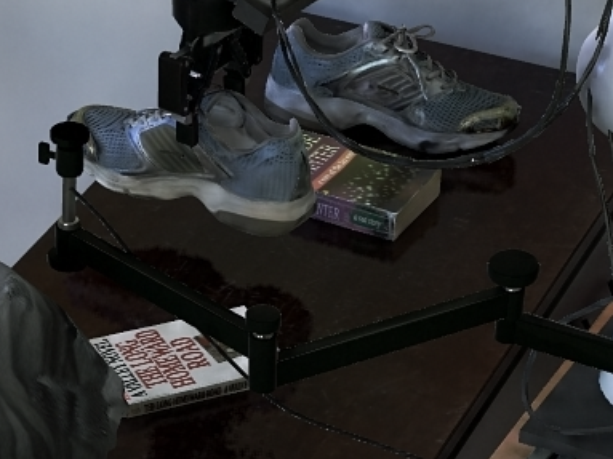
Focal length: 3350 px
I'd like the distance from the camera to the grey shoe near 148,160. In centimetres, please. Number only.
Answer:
323
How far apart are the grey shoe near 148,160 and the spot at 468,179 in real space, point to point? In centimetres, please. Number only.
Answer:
37
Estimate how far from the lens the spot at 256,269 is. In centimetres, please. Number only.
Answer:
325
